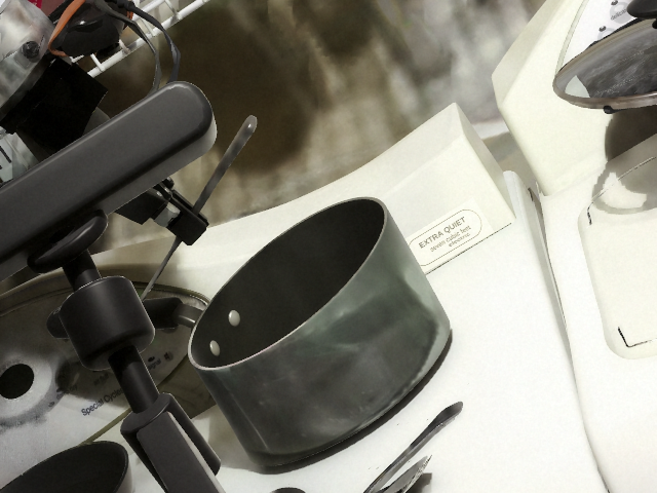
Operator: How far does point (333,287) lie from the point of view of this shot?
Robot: 1.99 metres
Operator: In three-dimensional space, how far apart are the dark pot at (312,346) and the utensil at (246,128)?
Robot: 0.17 metres
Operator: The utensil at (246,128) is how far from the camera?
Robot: 1.86 metres
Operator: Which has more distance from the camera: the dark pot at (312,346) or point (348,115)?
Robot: point (348,115)
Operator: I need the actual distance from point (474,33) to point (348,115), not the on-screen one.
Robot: 0.14 metres
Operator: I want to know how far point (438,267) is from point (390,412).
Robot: 0.22 metres
